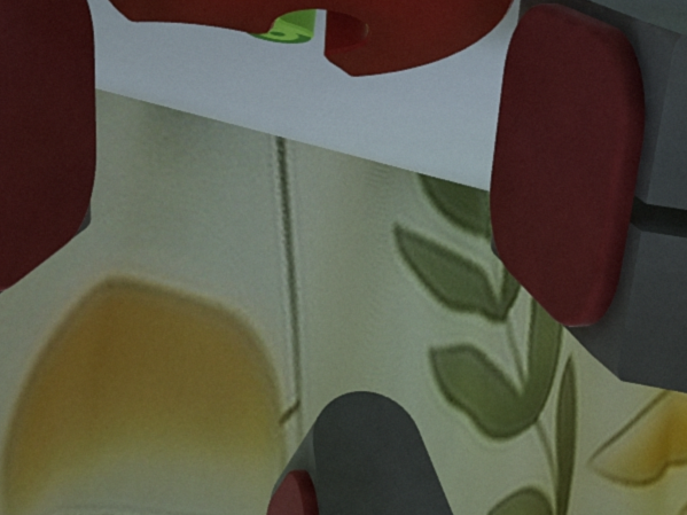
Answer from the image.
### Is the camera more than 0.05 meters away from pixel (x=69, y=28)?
Yes.

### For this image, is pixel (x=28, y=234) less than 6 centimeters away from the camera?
No.

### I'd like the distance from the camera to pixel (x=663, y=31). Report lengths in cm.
It's about 10.2 centimeters away.

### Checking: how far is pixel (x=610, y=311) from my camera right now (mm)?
Looks like 112 millimeters.

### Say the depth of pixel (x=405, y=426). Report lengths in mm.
Around 192 millimeters.

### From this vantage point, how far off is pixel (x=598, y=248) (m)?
0.109 meters from the camera.

